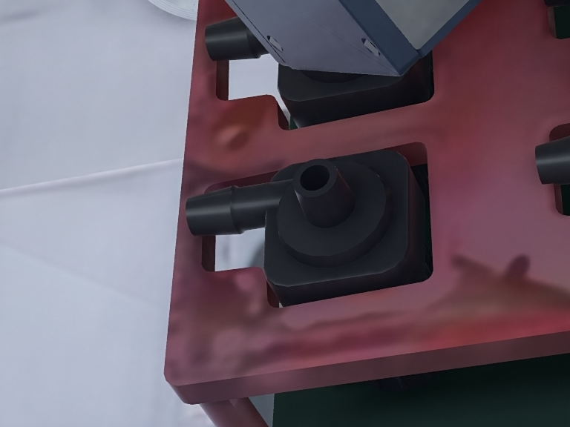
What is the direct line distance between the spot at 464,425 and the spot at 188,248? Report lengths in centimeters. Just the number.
9.2

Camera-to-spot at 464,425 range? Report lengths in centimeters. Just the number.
58.0

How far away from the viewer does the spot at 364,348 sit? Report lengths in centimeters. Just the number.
52.7

